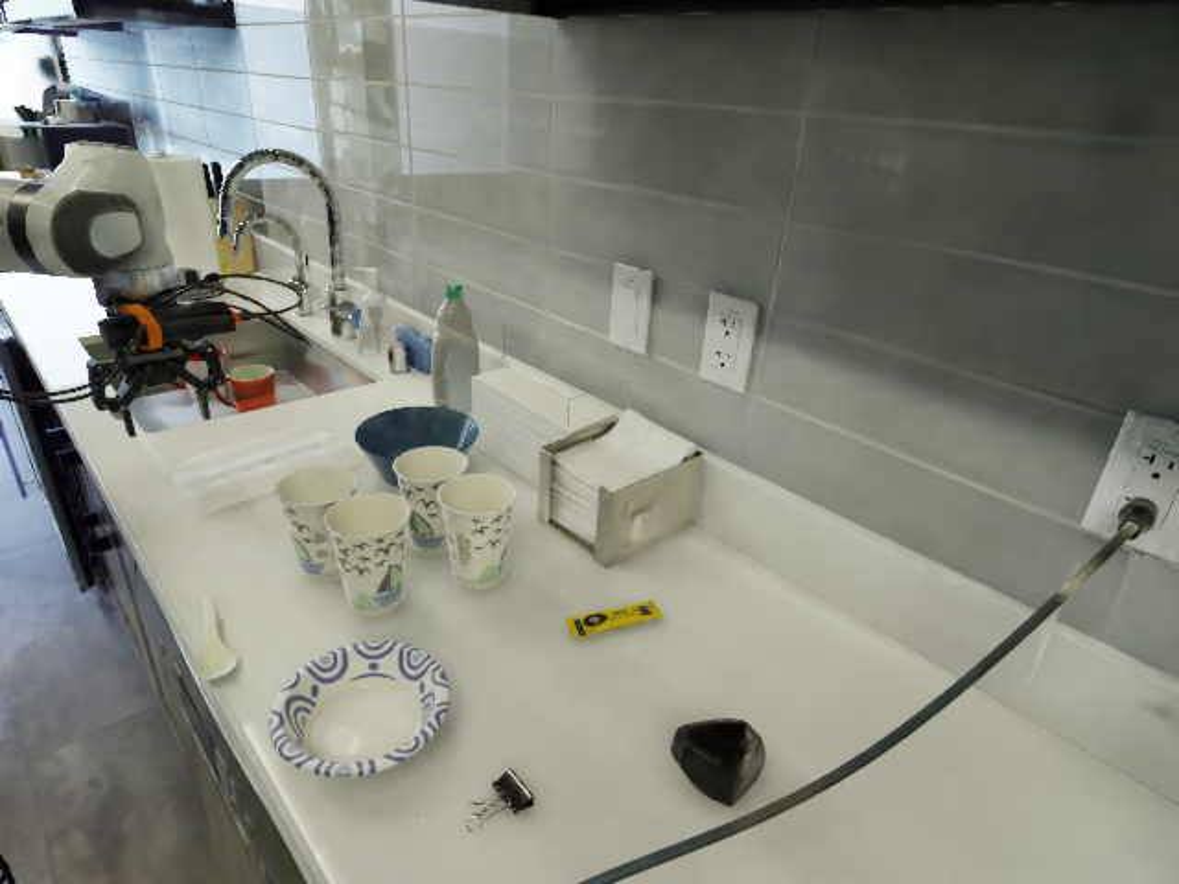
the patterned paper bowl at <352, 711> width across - 14.9 cm
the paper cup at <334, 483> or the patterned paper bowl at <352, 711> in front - The patterned paper bowl
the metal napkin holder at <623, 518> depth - 85.5 cm
